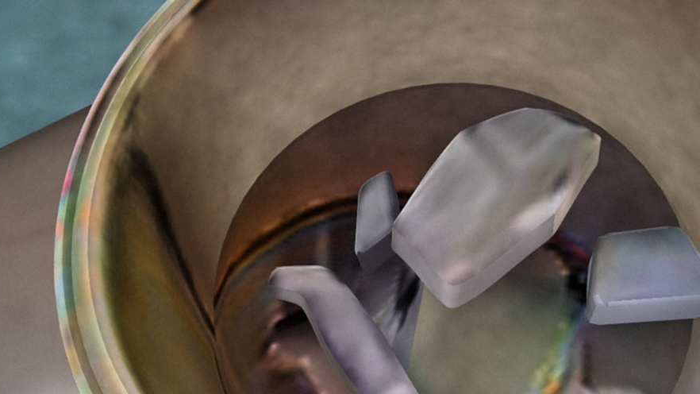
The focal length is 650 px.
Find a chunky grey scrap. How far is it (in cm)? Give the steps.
Pixel: (498, 177)
Edge pixels: (425, 284), (561, 113)
Size in the image = √((561 − 425)² + (284 − 113)²) = 218 px
Physical size ≈ 5.3 cm
Distance from the camera = focal length × physical size ÷ size in the image = 650 × 5.3 ÷ 218 = 15.8 cm
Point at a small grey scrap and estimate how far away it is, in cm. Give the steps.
Pixel: (383, 192)
Edge pixels: (374, 269), (381, 172)
Size in the image = √((381 − 374)² + (269 − 172)²) = 97 px
Physical size ≈ 2.6 cm
Distance from the camera = focal length × physical size ÷ size in the image = 650 × 2.6 ÷ 97 = 17.4 cm
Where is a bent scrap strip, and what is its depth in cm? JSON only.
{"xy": [380, 369], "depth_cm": 16.1}
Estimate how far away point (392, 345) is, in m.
0.17
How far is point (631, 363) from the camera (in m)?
0.16
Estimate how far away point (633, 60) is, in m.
0.17
